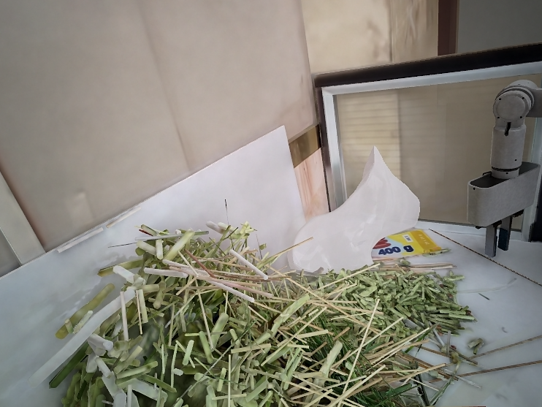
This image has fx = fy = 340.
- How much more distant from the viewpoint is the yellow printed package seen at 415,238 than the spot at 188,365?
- 55.6 centimetres
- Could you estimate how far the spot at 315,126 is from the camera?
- 98.6 centimetres
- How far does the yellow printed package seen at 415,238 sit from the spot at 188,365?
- 73.8 centimetres
